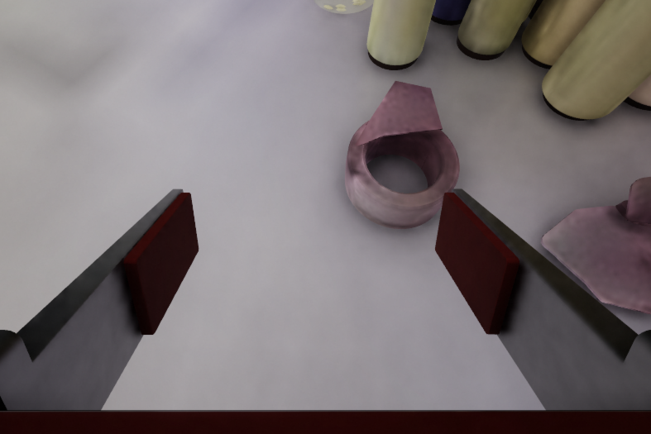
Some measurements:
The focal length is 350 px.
Query: Describe the move, relative to the hand, that would put the fingertips at the pink tape roll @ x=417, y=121. I need it in metres. Use signs: + is left and down and forward.
Result: [-0.060, -0.017, 0.092]
Query: Find: distance between gripper tips and the olive-yellow thread cone @ x=641, y=33. I need it in metres.
Result: 0.196
Query: Robot hand: nearer to the spot at pixel x=457, y=150 or to the pink cloth scrap @ x=642, y=263?
Result: spot at pixel x=457, y=150
Query: You're trying to reach the spot at pixel x=586, y=146. Move left or right?
Result: right
Query: How far ahead of the fingertips, in the direction they point, is the spot at pixel x=586, y=146 in metres?
Result: 0.112
